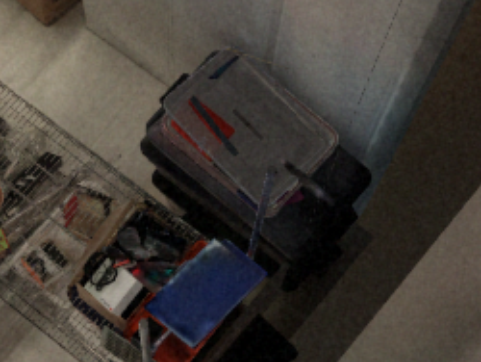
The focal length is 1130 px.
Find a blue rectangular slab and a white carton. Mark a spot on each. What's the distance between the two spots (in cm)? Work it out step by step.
Blue rectangular slab: pixel (212, 278), depth ≈ 331.2 cm
White carton: pixel (124, 295), depth ≈ 349.4 cm
Gap across the image ≈ 27.4 cm
Depth gap = 349.4 - 331.2 = 18.2 cm
Distance = sqrt(gap across the image^2 + depth gap^2) = sqrt(27.4^2 + 18.2^2) = 32.9 cm
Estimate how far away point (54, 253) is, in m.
4.204
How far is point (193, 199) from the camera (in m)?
4.298
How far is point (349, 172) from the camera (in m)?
3.795
